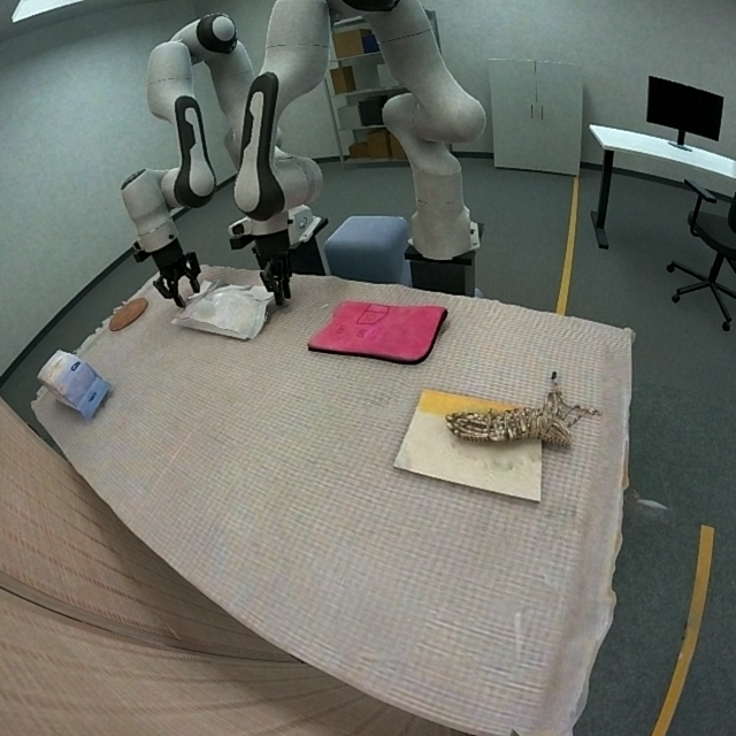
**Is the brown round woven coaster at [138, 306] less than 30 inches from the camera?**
No.

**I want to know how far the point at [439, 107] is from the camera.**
Roughly 22.8 inches.

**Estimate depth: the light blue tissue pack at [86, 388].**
Roughly 27.6 inches.

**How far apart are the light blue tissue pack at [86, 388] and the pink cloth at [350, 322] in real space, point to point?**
Roughly 25.2 inches.

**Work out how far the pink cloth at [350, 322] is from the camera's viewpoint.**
Roughly 29.4 inches.

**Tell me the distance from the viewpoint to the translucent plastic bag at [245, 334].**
Roughly 30.8 inches.

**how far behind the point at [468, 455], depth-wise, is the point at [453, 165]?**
Roughly 8.4 inches.

